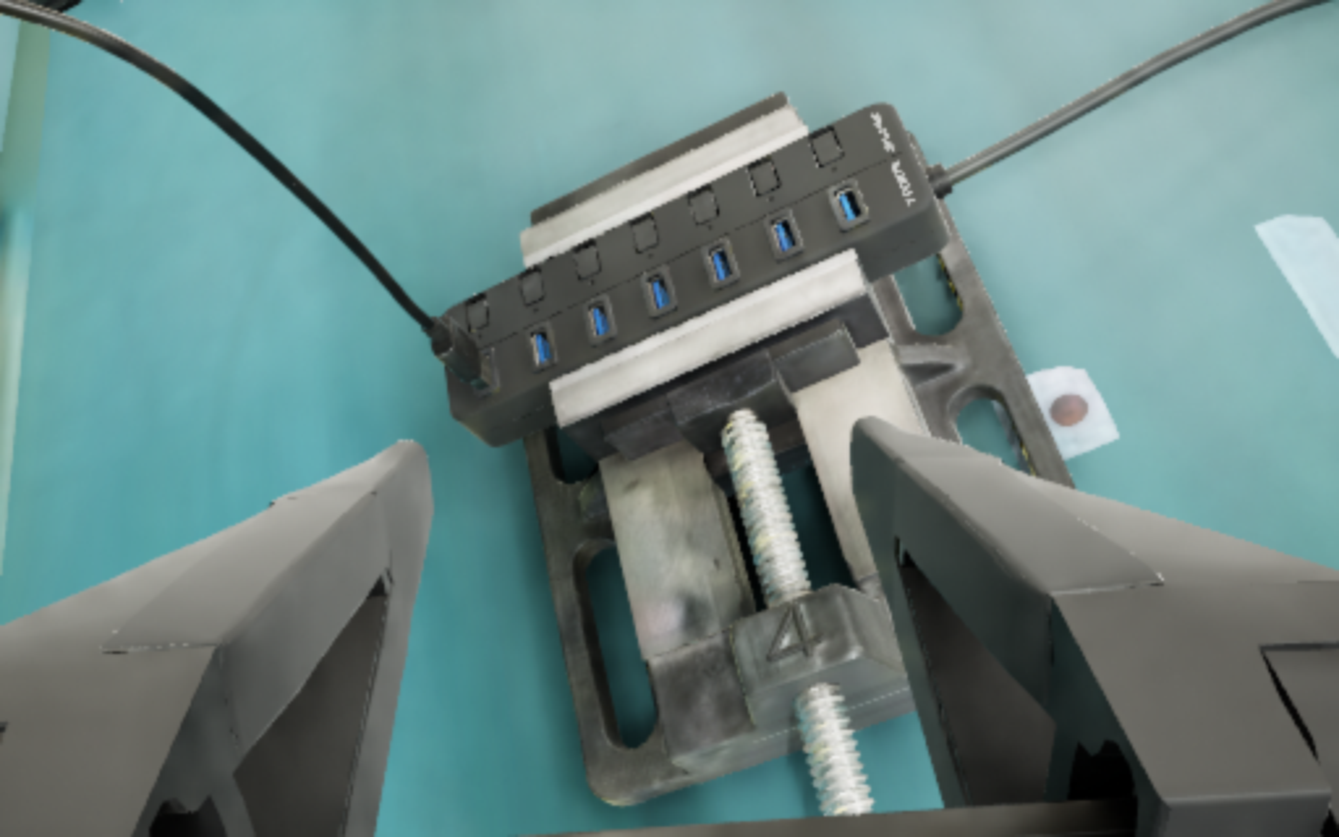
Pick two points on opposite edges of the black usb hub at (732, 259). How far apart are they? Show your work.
True span ≈ 16.8 cm
Edges: (447, 396), (938, 162)
Span in pixels = √((938 − 447)² + (396 − 162)²) = 544 px
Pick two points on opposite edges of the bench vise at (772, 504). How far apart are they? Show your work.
True span ≈ 12.8 cm
Edges: (687, 321), (874, 724)
Span in pixels = √((874 − 687)² + (724 − 321)²) = 444 px
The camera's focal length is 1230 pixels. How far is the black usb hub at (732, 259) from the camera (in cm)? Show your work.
Depth = focal length × true span ÷ span in pixels = 1230 × 16.8 ÷ 544 = 38.0 cm
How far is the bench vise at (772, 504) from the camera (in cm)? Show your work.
Depth = focal length × true span ÷ span in pixels = 1230 × 12.8 ÷ 444 = 35.5 cm
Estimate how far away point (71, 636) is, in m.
0.100
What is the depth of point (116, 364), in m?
0.558
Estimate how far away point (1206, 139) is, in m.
0.391
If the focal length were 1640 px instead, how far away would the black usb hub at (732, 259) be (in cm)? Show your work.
Depth = focal length × true span ÷ span in pixels = 1640 × 16.8 ÷ 544 = 50.6 cm
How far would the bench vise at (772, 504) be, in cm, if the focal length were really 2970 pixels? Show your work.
Depth = focal length × true span ÷ span in pixels = 2970 × 12.8 ÷ 444 = 85.6 cm
